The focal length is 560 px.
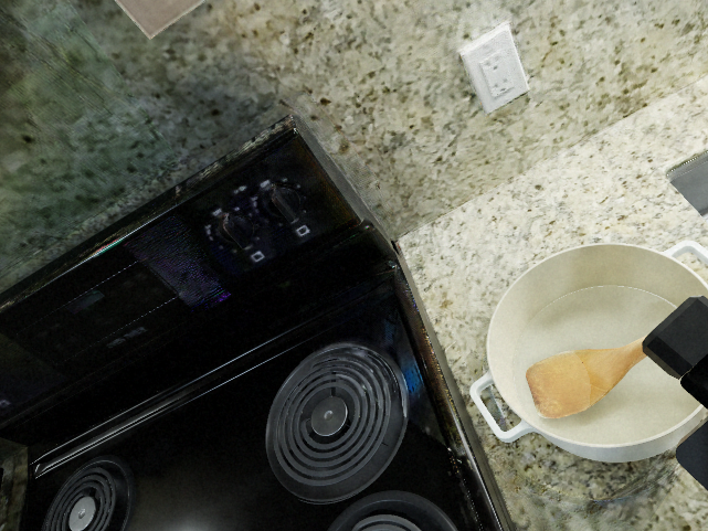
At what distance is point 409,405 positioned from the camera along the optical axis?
0.733 meters

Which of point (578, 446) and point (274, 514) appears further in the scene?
point (274, 514)

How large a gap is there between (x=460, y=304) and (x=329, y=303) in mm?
200

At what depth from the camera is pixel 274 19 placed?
66.0 cm

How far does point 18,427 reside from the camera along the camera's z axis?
97.5 cm

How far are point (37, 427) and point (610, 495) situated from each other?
919 mm

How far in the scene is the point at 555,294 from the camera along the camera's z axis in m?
0.734

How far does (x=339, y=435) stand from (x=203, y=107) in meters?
0.477

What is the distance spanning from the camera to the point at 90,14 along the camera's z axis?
0.614 m

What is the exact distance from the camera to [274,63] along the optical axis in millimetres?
698

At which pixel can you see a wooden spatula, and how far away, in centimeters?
(619, 363), 63.5 centimeters

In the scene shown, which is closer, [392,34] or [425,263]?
[392,34]

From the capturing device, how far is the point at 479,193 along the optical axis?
932mm

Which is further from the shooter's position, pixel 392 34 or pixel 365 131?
pixel 365 131

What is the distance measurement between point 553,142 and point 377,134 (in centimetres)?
29.5

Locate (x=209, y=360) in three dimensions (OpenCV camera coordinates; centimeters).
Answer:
(-23.9, 15.8, 93.3)

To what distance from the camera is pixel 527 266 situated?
822 millimetres

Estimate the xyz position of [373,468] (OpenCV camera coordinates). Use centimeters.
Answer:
(2.6, 26.8, 73.2)

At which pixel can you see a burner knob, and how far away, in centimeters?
(231,230), 70.9 centimeters
